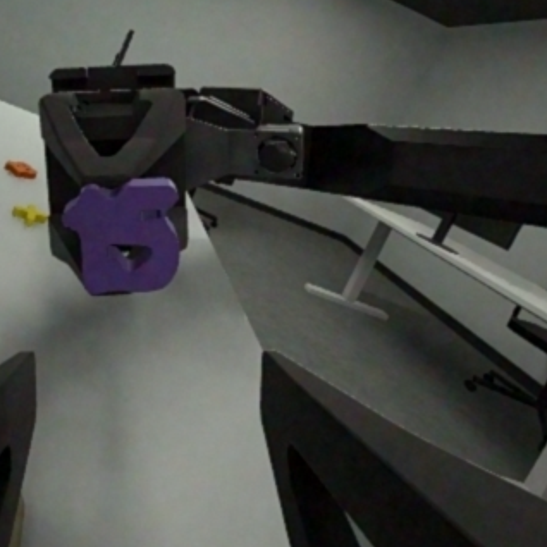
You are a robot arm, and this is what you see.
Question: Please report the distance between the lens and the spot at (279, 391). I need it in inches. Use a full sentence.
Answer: The spot at (279, 391) lies at roughly 3.2 in from the camera.

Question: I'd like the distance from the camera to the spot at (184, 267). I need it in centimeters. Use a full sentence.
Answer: Relative to the camera, the spot at (184, 267) sits at a depth of 45.4 cm.

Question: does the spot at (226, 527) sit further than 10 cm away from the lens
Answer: Yes.

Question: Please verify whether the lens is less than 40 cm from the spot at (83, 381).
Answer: Yes.

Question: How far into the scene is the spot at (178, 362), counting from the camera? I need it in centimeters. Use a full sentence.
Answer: Relative to the camera, the spot at (178, 362) sits at a depth of 31.6 cm.

